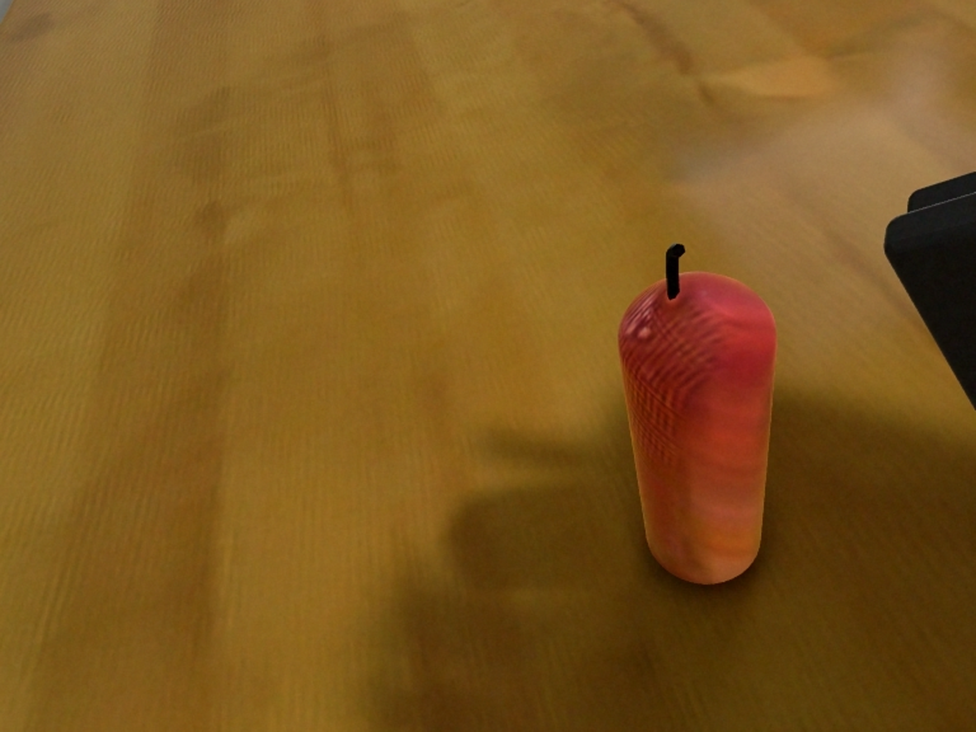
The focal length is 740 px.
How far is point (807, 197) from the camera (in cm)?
24.1
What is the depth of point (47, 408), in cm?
26.1
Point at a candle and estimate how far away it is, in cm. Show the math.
Location: (722, 417)
Edge pixels: (626, 408), (771, 420)
Size in pixels = sqrt((771 - 626)^2 + (420 - 408)^2) = 145 px
Actual size: about 2.5 cm
Distance from the camera = focal length * actual size / size in pixels = 740 * 2.5 / 145 = 12.8 cm
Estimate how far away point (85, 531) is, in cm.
22.1
